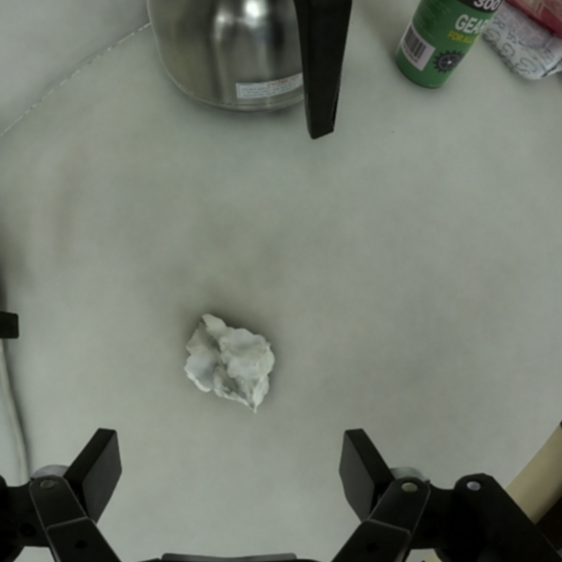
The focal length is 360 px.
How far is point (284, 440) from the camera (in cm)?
25.8
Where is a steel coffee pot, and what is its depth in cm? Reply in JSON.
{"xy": [256, 47], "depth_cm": 21.7}
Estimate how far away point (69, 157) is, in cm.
31.2
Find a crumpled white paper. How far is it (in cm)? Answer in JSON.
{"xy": [245, 361], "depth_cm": 21.2}
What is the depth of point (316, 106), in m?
0.217
